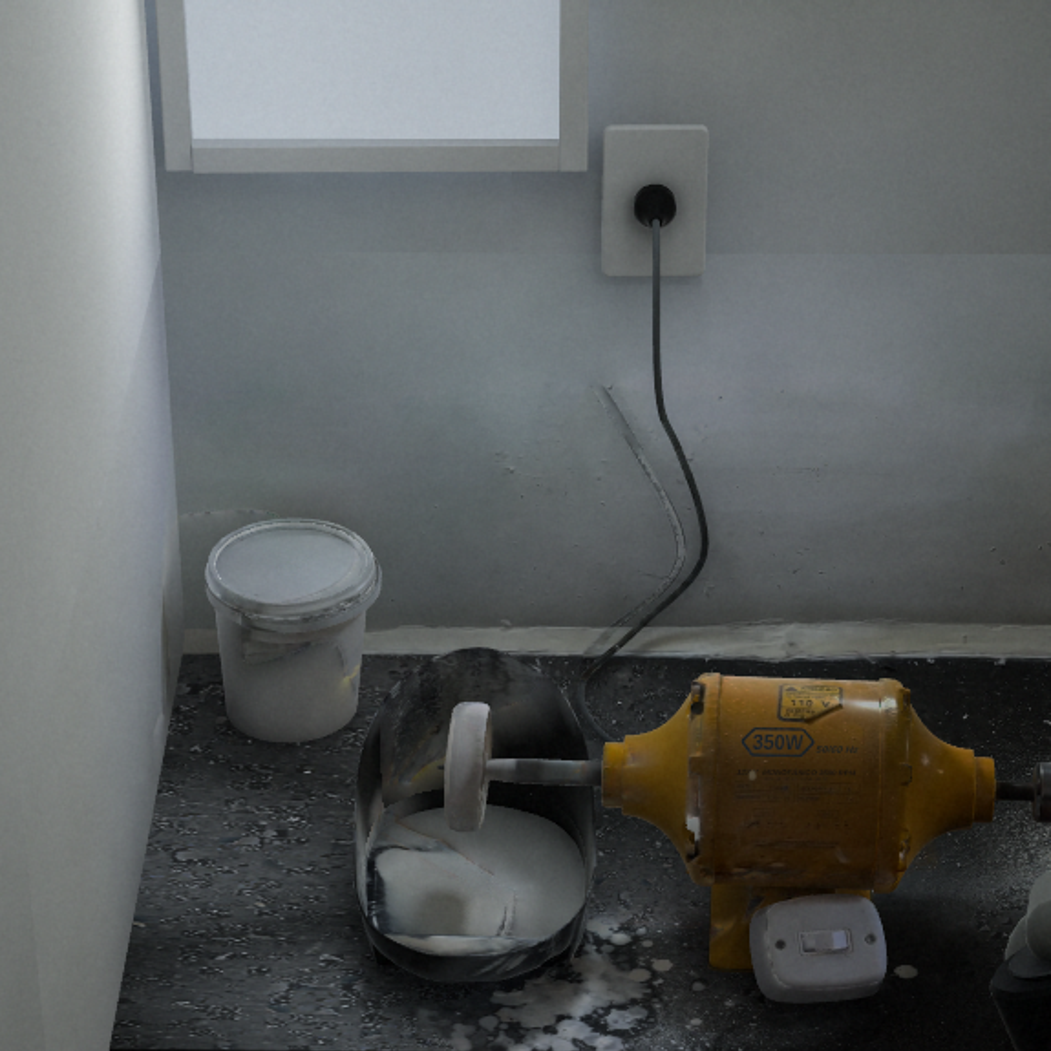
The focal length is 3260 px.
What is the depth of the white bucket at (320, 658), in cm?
240.0
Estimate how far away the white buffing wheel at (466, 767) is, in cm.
217.3
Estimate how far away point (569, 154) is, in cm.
229.0
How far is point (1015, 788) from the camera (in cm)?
212.3
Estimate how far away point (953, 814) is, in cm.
211.0
